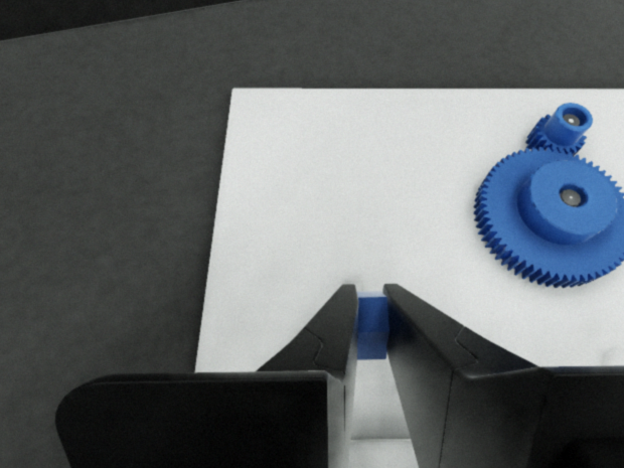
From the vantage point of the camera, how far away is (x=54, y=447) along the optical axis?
135 millimetres

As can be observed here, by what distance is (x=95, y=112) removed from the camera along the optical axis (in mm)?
201

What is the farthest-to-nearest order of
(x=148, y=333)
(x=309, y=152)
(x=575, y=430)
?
(x=309, y=152)
(x=148, y=333)
(x=575, y=430)

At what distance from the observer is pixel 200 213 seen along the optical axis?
172mm

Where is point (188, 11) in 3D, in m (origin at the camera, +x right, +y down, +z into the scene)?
(-0.071, -0.131, 0.231)

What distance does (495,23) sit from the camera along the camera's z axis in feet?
0.707

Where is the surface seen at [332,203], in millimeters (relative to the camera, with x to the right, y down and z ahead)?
(10, -13, 163)

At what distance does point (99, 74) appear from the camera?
0.212 metres

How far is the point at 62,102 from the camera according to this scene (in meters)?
0.205

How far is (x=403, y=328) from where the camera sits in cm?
8.5

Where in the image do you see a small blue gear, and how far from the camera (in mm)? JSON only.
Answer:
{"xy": [550, 130], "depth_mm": 157}

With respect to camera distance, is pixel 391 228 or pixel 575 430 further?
pixel 391 228

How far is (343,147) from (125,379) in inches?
5.99

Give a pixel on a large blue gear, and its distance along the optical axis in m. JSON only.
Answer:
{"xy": [603, 241], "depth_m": 0.137}

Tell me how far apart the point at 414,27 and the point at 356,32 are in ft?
0.111

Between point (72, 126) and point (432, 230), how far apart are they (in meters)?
0.183

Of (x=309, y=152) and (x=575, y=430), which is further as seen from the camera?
(x=309, y=152)

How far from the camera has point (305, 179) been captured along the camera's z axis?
169 mm

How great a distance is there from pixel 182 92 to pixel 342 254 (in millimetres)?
126
